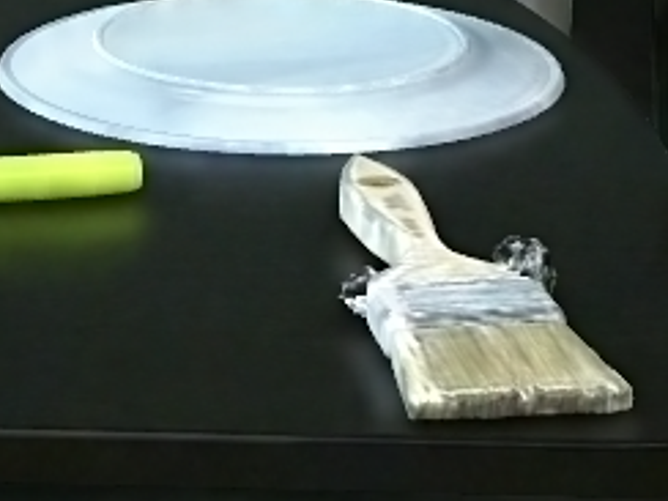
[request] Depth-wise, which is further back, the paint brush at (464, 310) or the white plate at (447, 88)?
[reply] the white plate
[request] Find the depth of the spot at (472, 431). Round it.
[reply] 1.4 meters
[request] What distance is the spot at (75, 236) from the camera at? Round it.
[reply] 1.6 meters
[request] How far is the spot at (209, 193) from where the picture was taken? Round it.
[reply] 1.6 meters
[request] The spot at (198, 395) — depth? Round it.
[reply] 1.4 meters
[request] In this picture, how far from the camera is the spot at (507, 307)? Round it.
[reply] 1.5 meters
